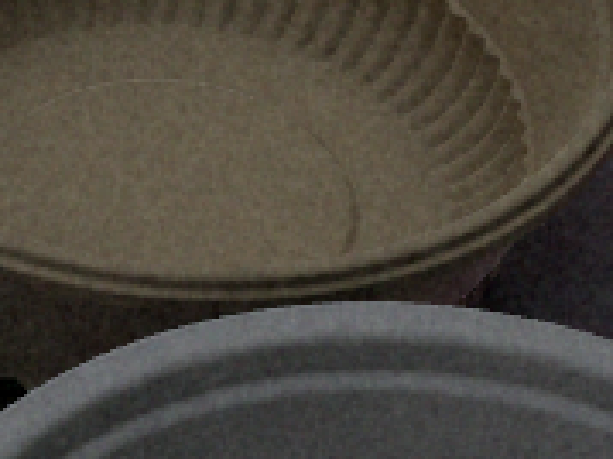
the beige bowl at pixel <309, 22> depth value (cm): 79.5
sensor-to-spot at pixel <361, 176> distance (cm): 77.2
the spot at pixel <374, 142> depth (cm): 77.9
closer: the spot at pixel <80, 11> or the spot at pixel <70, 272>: spot at pixel <70, 272>
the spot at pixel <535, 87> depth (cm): 75.9
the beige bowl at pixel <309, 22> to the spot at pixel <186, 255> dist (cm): 6.1
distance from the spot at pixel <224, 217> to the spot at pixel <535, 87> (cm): 5.5
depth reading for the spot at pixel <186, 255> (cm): 75.3
